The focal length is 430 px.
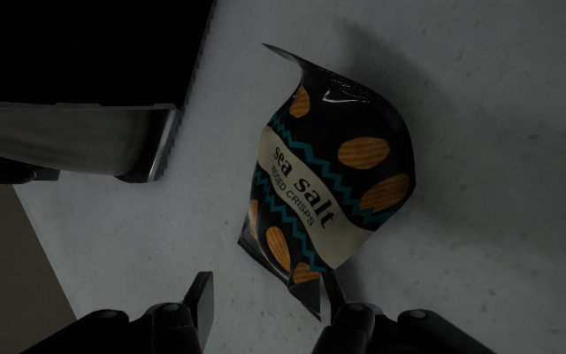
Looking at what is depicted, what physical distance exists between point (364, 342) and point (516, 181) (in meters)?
0.132

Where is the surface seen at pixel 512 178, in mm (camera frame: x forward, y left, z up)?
(202, -109, -1)

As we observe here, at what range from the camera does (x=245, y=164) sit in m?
0.343

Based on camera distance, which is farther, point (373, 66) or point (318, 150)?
point (373, 66)

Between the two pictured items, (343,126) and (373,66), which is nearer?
(343,126)

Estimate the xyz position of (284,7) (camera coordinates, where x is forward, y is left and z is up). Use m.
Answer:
(0.317, -0.001, 0.126)

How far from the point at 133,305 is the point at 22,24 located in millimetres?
305

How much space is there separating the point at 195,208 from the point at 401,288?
0.702 ft

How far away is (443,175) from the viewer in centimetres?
22.6

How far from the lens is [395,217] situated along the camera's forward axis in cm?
24.5

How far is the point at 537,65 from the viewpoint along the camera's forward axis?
19.6 centimetres

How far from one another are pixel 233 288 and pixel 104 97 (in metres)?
0.191

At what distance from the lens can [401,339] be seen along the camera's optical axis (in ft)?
0.426

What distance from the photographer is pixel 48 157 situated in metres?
0.399

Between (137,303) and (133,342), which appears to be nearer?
(133,342)

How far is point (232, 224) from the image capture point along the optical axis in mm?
352

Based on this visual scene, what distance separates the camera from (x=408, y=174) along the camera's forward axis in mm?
196
